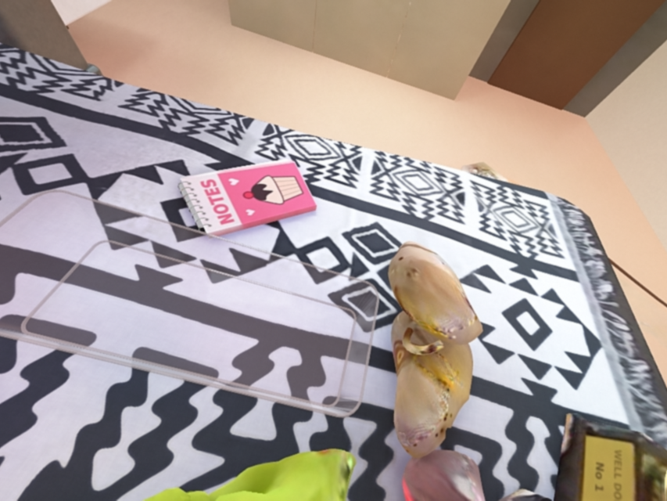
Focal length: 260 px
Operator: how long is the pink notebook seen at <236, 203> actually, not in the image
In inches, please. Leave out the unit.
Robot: 5.0
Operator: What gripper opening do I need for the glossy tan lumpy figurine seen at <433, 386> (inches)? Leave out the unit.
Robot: 2.8
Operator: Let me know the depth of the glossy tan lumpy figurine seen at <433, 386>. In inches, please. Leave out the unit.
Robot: 7.4
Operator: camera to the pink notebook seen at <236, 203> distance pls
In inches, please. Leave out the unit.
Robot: 11.1
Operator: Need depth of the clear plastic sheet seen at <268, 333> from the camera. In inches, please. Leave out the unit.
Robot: 9.2
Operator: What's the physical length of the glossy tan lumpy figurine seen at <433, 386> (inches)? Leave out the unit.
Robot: 5.6
